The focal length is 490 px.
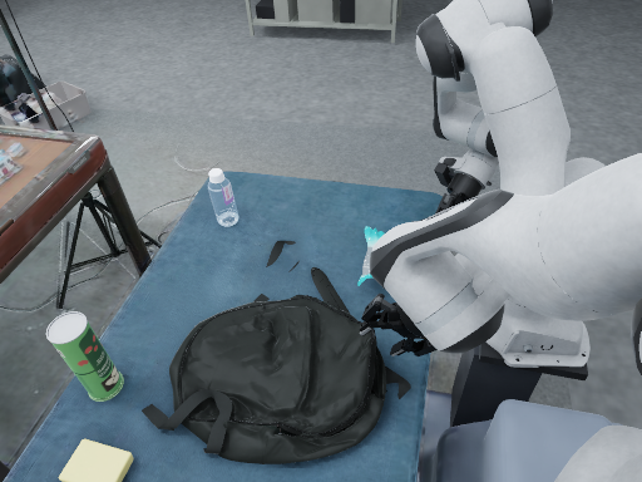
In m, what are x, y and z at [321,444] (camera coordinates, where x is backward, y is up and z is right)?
(-0.895, -0.369, 0.001)

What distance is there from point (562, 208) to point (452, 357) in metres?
1.632

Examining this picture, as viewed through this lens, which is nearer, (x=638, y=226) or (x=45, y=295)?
(x=638, y=226)

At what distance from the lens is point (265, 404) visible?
3.052 feet

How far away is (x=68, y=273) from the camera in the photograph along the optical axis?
211.0 centimetres

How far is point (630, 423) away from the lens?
168.4 centimetres

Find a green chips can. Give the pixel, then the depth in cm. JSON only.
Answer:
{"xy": [88, 345], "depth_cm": 89.0}

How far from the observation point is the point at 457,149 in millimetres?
2899

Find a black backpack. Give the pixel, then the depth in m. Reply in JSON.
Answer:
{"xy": [309, 352], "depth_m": 0.989}

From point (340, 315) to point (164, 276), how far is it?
1.530 feet

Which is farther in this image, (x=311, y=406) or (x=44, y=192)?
(x=44, y=192)

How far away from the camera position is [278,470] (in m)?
0.879

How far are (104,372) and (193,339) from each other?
0.596 feet

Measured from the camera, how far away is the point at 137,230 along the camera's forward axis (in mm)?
2015

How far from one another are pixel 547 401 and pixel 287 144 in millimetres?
1987

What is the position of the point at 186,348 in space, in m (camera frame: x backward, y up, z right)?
(-1.032, -0.224, -0.281)

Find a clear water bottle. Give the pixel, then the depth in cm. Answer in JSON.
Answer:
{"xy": [222, 193], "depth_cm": 126.5}

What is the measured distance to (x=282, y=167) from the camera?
2855mm

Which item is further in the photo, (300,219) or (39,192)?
(39,192)

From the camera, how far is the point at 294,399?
925 millimetres
